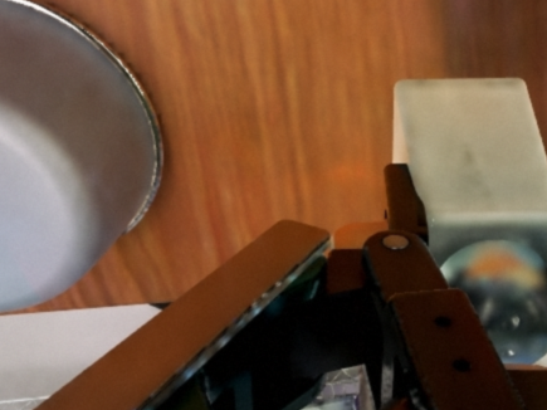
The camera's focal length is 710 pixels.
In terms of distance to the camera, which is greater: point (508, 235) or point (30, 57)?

point (30, 57)

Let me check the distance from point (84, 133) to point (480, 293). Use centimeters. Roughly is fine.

15

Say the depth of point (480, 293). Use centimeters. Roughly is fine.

13

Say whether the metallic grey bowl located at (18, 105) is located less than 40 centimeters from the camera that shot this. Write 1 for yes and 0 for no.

1

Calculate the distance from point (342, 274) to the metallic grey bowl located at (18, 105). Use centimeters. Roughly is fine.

13

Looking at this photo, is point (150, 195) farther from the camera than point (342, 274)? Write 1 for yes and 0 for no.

1

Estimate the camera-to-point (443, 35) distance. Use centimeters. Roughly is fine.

24

